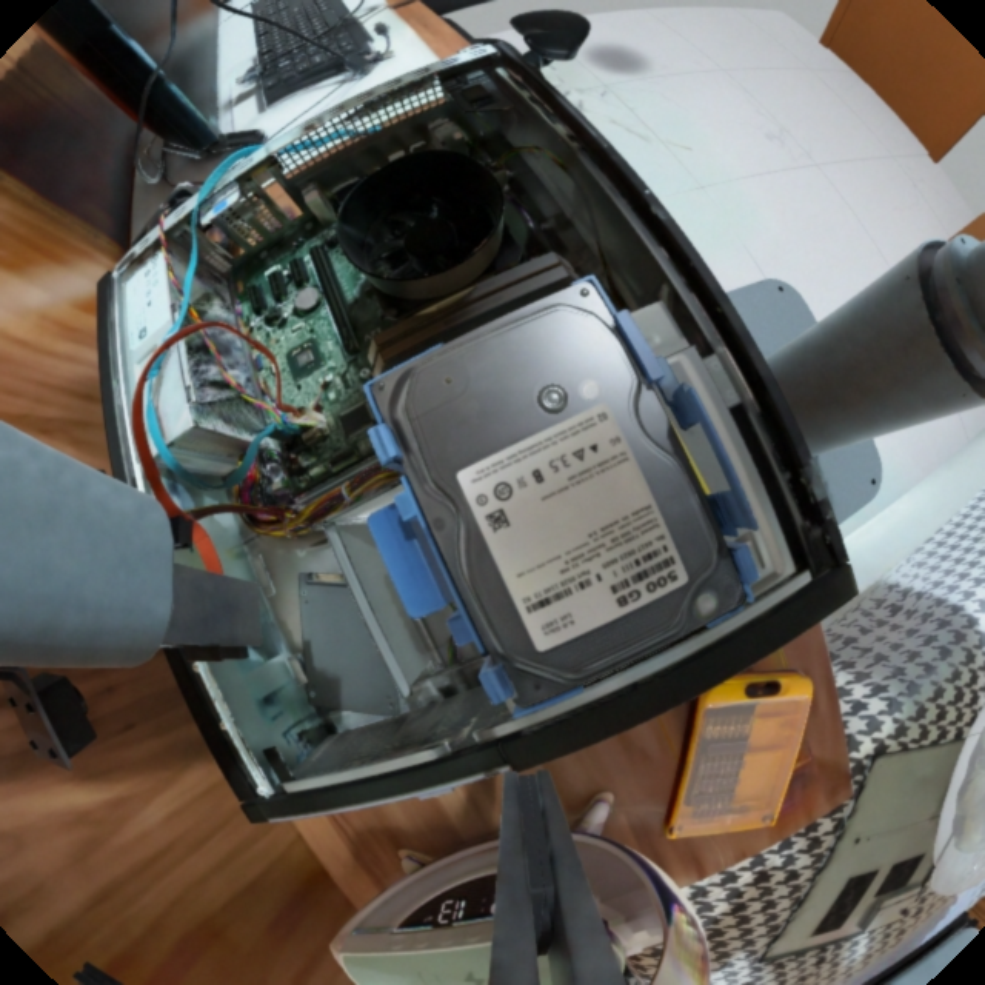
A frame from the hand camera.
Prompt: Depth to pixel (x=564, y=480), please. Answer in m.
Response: 0.165

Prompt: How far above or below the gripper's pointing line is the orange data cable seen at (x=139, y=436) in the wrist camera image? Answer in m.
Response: up: 0.123

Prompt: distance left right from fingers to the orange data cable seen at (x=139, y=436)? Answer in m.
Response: left: 0.152

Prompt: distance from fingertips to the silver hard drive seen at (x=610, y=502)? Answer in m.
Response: 0.110

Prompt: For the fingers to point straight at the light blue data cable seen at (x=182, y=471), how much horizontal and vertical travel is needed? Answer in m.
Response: left: 0.189, then up: 0.118

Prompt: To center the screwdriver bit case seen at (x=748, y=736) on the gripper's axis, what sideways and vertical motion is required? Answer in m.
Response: right: 0.164, then down: 0.058

